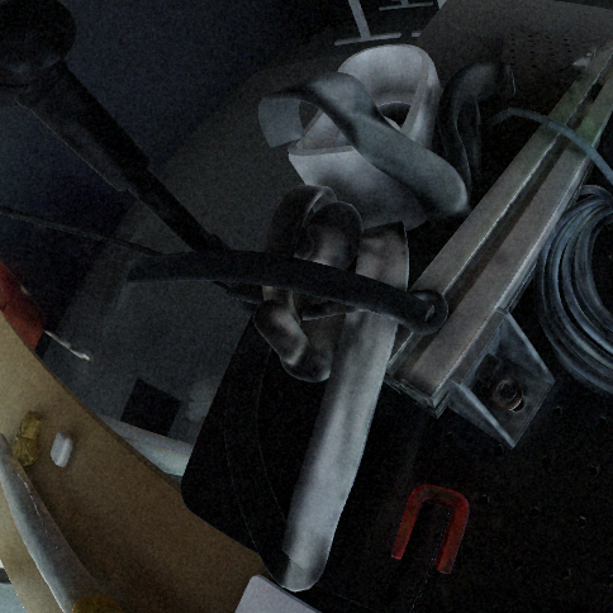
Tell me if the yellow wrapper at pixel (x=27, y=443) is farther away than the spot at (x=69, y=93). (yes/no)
Yes
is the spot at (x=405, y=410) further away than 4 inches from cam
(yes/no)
Yes
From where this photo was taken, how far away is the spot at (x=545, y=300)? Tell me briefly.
I'd say 6.0 inches.
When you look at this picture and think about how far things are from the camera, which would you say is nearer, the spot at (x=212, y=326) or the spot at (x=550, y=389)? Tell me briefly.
It's the spot at (x=550, y=389).
